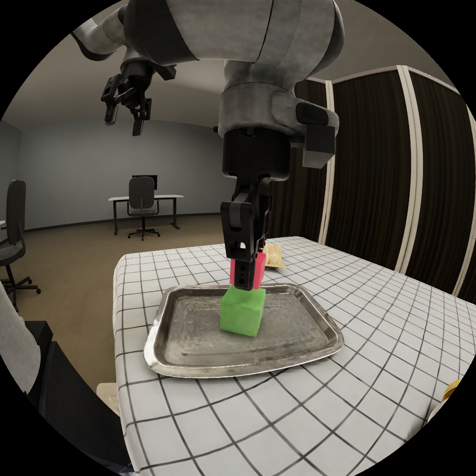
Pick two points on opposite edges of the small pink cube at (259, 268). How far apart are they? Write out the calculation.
Actual size ≈ 4.6 cm
Edges: (257, 289), (261, 252)
Size in the image = sqrt((261 - 257)^2 + (289 - 252)^2) = 37 px
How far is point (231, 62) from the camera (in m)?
0.133
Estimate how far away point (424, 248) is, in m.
0.553
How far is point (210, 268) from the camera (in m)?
0.429
